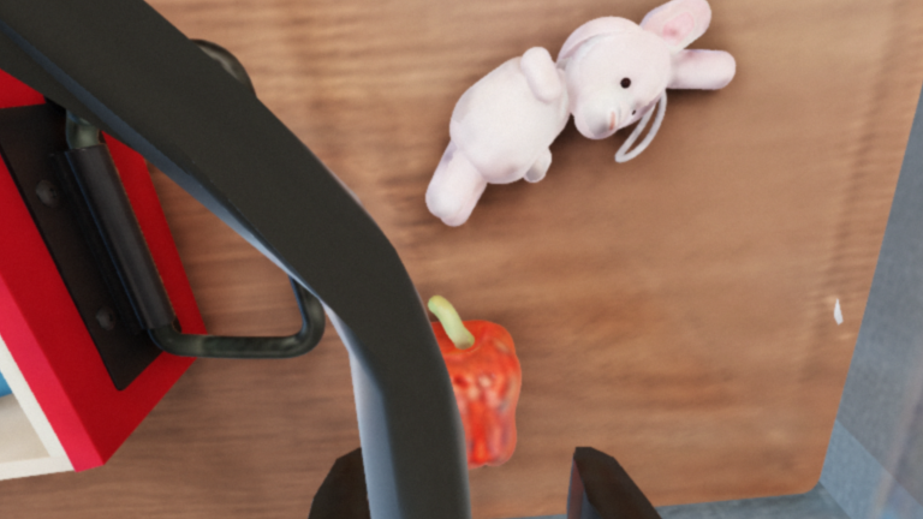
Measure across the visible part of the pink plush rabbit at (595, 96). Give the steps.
Real size ≈ 9.5 cm
Edges: (436, 169), (699, 49)
Size in pixels = √((699 - 436)² + (169 - 49)²) = 289 px
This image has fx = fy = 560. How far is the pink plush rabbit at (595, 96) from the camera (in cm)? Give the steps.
Depth = focal length · real size / size in pixels = 560 · 9.5 / 289 = 18.4 cm
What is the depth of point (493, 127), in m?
0.18
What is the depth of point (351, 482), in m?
0.14
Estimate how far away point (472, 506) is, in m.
0.29
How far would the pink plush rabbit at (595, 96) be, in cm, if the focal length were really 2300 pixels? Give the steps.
Depth = focal length · real size / size in pixels = 2300 · 9.5 / 289 = 75.6 cm
